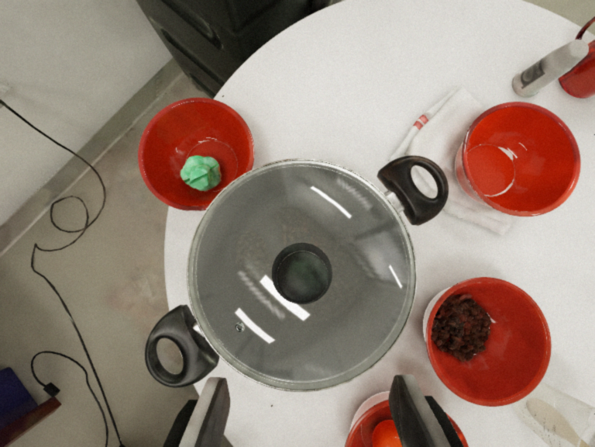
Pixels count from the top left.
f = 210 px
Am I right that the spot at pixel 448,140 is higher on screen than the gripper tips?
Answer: Yes.
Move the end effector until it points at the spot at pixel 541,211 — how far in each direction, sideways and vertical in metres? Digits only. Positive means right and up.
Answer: [0.326, 0.001]
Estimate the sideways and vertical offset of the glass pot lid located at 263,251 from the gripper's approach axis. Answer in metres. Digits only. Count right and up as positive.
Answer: [-0.040, -0.011]
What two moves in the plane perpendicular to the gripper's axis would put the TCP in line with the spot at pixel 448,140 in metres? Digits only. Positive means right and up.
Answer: [0.238, 0.087]
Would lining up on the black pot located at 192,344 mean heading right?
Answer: No.
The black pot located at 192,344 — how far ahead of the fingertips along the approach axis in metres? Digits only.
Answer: 0.101
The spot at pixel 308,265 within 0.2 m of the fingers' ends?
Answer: Yes.
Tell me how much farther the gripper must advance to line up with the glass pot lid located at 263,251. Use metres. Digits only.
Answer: 0.123
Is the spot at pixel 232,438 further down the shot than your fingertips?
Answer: Yes.
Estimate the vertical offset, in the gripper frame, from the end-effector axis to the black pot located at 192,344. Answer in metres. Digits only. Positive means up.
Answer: -0.114
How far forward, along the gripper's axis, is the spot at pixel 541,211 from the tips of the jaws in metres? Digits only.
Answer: 0.210
